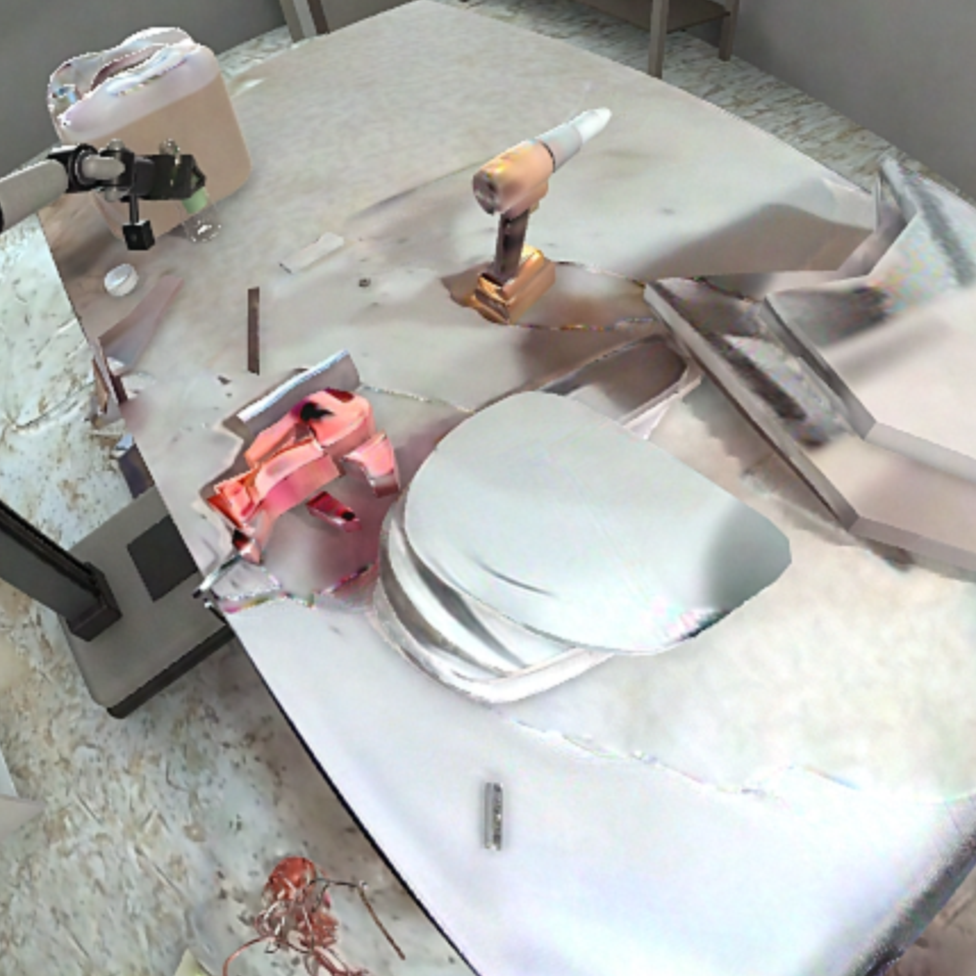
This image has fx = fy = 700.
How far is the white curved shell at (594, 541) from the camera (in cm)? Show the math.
Actual size: about 33.8 cm
Opposite edges: (437, 447), (723, 618)
Size in the image = sqrt((723 - 437)^2 + (618 - 447)^2) = 333 px
Depth = focal length * actual size / size in the image = 700 * 33.8 / 333 = 71.1 cm
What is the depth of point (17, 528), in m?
1.270
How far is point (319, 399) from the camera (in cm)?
79.0
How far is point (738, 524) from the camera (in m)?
0.668
